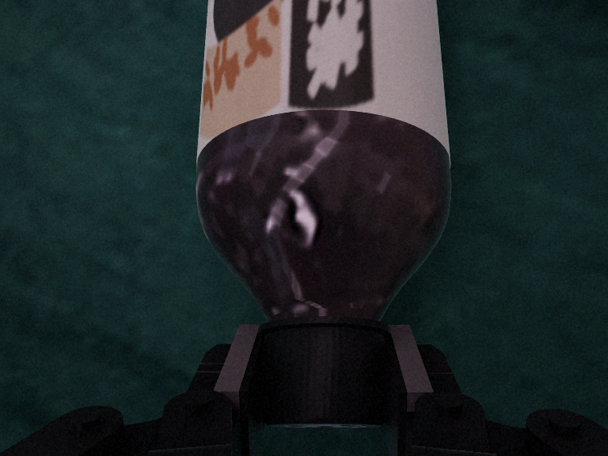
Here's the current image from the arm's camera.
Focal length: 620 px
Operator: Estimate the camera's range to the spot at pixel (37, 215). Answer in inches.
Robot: 9.3
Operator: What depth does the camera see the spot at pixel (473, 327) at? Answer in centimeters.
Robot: 22.9
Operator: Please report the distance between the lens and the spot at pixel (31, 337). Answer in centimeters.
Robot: 23.5
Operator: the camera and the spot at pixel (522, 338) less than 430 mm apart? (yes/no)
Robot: Yes.
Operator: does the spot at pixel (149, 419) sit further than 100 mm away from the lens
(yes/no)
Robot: Yes.
